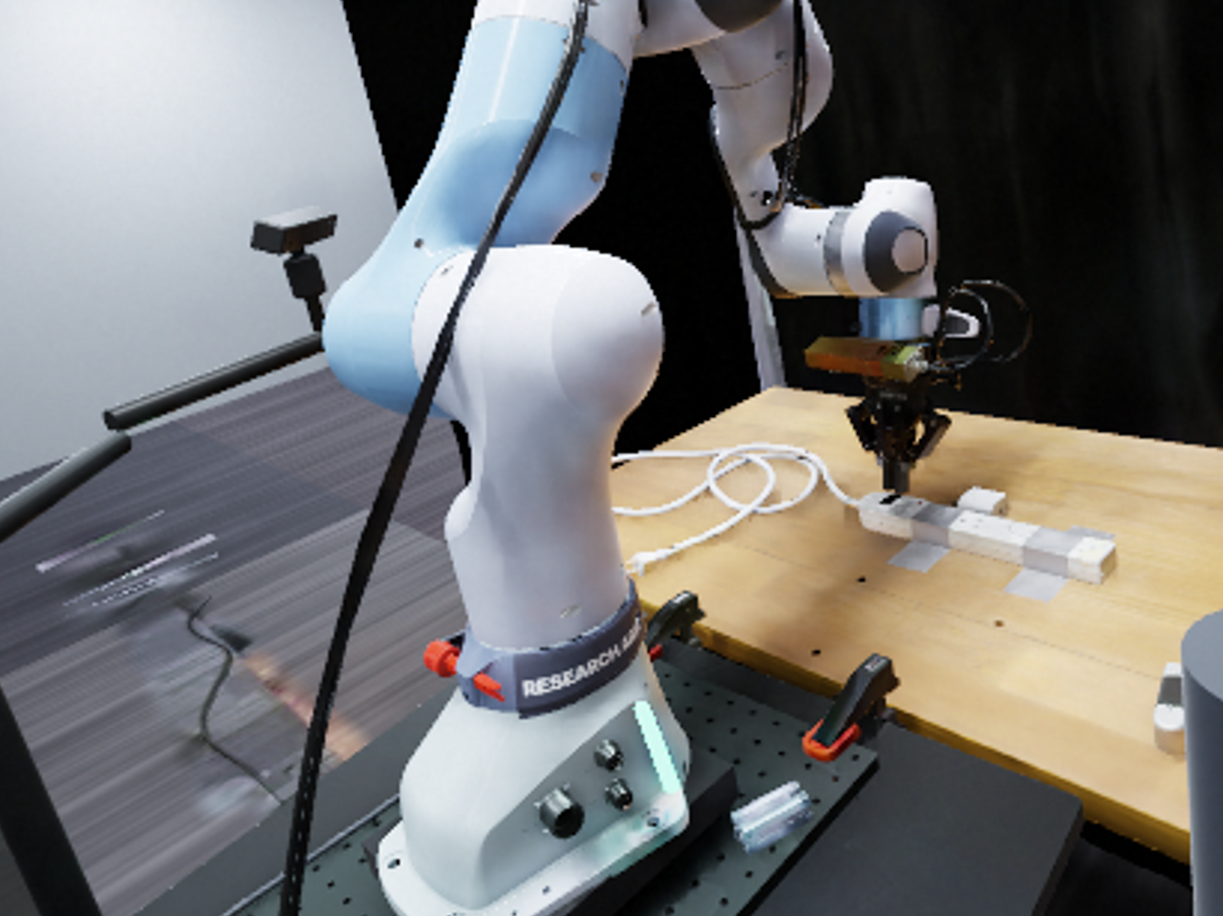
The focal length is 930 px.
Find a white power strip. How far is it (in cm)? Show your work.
Location: (964, 538)
Endpoints: (948, 528), (1022, 544)
Span in pixels = sqrt((1022 - 948)**2 + (544 - 528)**2) = 76 px
Physical span ~ 7.9 cm
Depth = focal length * physical span / span in pixels = 930 * 7.9 / 76 = 96.7 cm
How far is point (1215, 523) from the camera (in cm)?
96.4
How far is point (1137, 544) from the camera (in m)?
0.954
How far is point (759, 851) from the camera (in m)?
0.632
